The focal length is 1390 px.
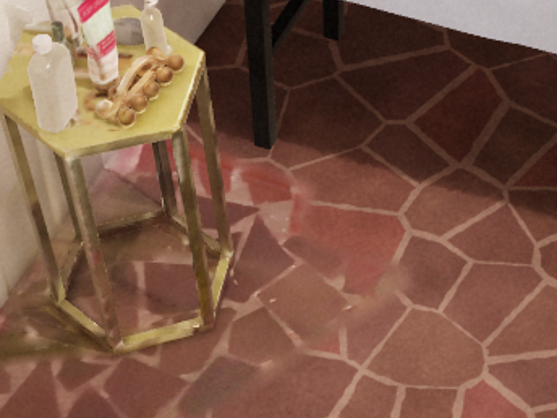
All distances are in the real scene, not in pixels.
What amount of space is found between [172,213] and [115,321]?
0.34 m

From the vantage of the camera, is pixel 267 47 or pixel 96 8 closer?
pixel 96 8

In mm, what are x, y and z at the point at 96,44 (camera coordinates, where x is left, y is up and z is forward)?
(295, 267, 2271)

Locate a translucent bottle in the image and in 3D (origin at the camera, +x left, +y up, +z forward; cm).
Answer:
[57,83], at (34.9, 19.9, 222.0)

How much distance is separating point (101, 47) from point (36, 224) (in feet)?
1.46

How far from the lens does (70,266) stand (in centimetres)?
280.8

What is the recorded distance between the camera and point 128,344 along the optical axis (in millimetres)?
2675

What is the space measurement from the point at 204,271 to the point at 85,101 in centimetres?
42.1

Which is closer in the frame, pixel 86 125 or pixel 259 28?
pixel 86 125

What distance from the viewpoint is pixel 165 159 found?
2.77 metres

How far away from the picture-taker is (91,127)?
2.30 m

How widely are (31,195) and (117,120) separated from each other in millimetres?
306

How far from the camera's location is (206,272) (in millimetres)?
2591

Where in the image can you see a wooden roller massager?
[125,102]

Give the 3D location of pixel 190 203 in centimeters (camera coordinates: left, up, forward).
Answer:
(15.3, 1.0, 243.4)

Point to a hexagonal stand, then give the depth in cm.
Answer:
[21, 107], 234.0 cm

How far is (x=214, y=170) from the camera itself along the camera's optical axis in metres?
2.61

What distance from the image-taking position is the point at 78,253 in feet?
9.30

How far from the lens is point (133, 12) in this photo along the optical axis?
2493 mm
